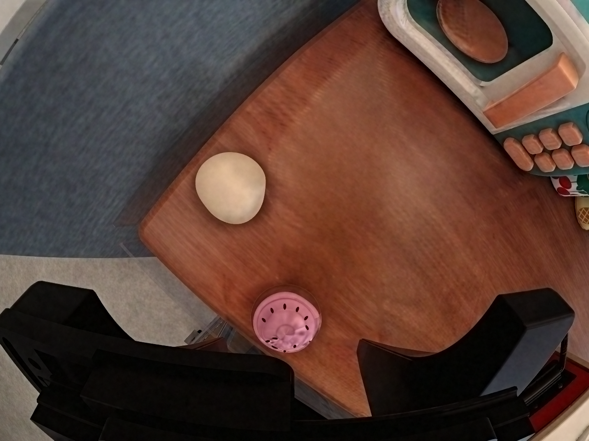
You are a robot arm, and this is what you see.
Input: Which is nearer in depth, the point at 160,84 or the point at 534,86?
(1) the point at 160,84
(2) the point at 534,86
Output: 2
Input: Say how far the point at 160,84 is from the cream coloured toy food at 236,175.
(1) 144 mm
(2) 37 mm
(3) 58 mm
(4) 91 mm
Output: 4
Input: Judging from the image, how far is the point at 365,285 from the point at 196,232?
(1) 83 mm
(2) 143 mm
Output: 2
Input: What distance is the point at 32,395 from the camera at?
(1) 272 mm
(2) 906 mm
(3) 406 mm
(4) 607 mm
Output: 2
